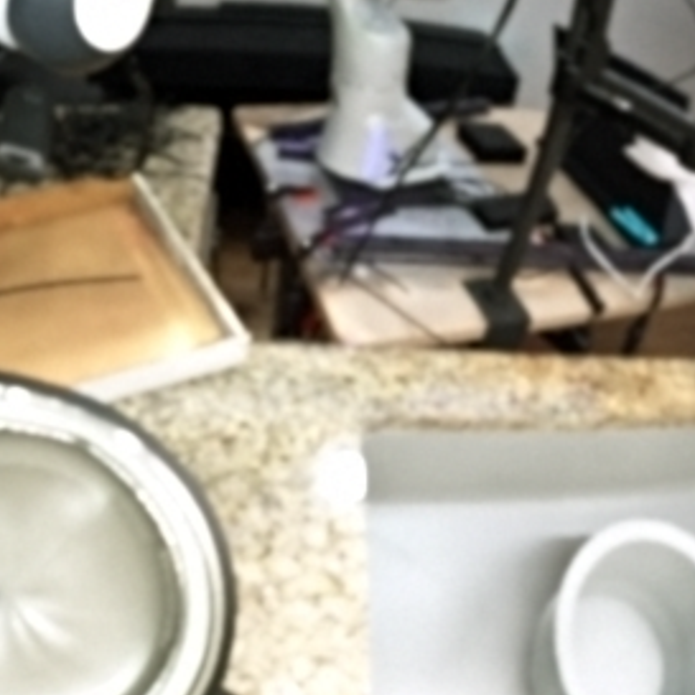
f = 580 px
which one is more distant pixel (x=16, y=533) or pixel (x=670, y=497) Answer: pixel (x=670, y=497)
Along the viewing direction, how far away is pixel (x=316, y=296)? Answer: about 775 mm
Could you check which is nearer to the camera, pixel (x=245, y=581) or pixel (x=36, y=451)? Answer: pixel (x=36, y=451)
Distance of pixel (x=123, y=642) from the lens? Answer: about 310 mm
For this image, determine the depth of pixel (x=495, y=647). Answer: about 531 mm
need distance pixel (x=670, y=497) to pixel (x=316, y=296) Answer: about 555 mm
